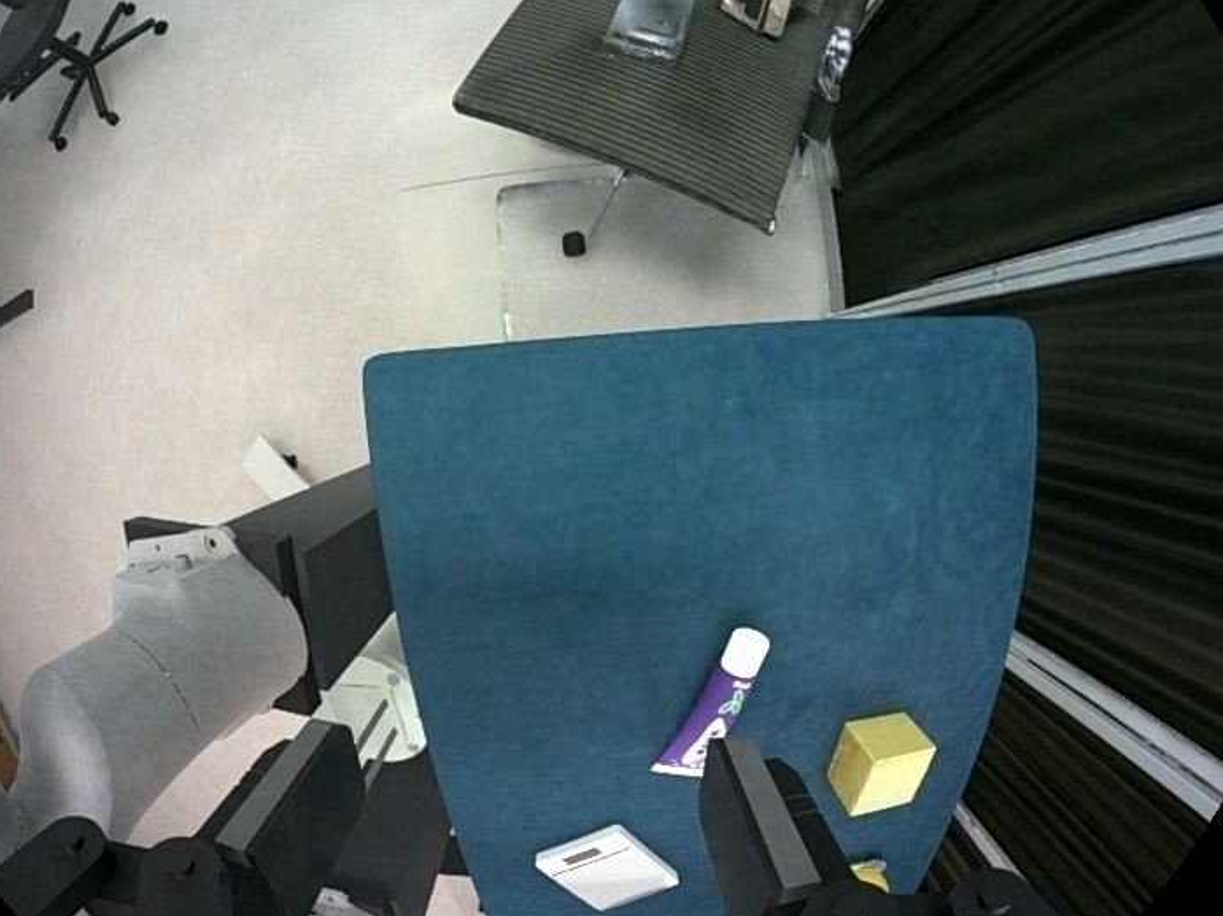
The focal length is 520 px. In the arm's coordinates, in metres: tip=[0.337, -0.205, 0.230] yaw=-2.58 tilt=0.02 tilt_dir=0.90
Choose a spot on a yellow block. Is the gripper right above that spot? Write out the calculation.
Yellow block: pixel (875, 780)
Where the gripper would land: (571, 477)
Gap right in the image ≈ 0.268 m
Gap up in the image ≈ -0.269 m
Image right, in the arm's axes = (cos(yaw), sin(yaw)) = (cos(-2.58), sin(-2.58)) = (-0.846, -0.533)
Image up, in the arm's axes = (-sin(yaw), cos(yaw)) = (0.533, -0.846)
Move = gap right × image right + gap up × image up = 0.268 × (-0.846, -0.533) + (-0.269) × (0.533, -0.846) = (-0.370, 0.085) m
Target = tip + move = (0.337, -0.205) + (-0.370, 0.085) = (-0.033, -0.120) m
Distance to move = √((-0.370)² + 0.085²) = 0.380 m
Lined up (within 0.02 m)? 0.380 ≥ 0.02, so no
